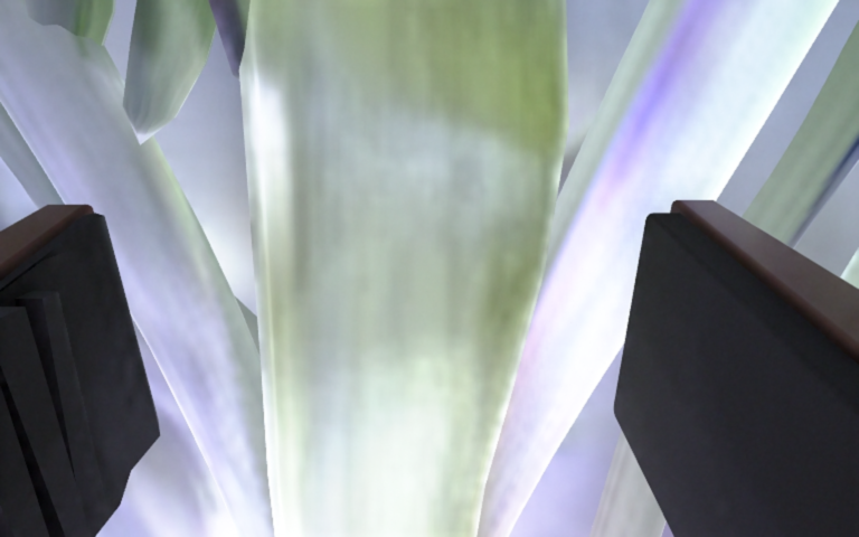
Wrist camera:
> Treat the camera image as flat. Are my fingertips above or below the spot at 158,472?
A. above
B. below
A. above
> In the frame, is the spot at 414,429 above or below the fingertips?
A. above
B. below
B. below
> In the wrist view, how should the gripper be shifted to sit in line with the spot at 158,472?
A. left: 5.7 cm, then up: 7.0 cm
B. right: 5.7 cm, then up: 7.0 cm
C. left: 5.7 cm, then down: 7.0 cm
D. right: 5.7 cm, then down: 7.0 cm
C. left: 5.7 cm, then down: 7.0 cm
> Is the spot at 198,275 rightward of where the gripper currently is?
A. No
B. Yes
A. No
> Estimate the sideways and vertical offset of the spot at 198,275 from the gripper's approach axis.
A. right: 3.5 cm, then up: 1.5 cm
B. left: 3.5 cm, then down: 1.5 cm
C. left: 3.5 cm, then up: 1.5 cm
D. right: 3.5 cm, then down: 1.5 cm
B. left: 3.5 cm, then down: 1.5 cm
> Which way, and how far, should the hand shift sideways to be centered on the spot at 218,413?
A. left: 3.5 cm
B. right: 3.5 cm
A. left: 3.5 cm
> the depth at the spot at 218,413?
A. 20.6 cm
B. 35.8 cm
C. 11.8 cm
C. 11.8 cm
